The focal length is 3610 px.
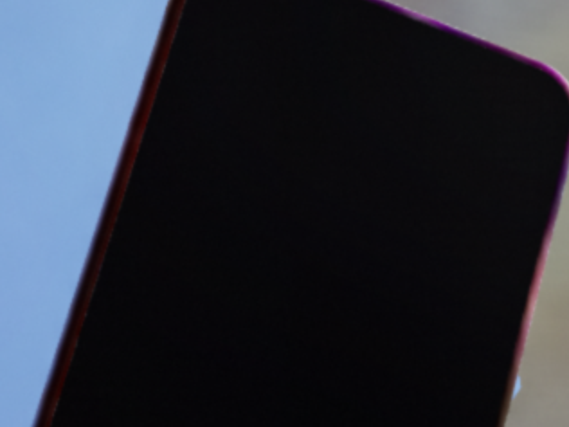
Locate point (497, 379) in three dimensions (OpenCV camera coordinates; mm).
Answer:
(43, 34, 729)

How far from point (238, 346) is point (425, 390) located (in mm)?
39

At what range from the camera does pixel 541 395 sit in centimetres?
97.9

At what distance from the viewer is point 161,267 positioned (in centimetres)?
71.7

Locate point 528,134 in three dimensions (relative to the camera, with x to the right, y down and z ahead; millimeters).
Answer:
(51, -17, 755)

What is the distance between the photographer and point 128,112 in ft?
3.126

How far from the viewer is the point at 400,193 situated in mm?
740

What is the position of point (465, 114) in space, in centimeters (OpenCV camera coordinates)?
(3.8, -2.1, 75.2)

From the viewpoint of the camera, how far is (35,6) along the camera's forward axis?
3.126ft

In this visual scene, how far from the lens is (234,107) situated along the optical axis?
0.737 metres

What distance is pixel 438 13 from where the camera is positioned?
1017 mm

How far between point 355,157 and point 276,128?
17 mm

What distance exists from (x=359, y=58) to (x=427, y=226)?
0.128 ft

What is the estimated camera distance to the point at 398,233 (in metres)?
0.736

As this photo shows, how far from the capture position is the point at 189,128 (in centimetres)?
73.2
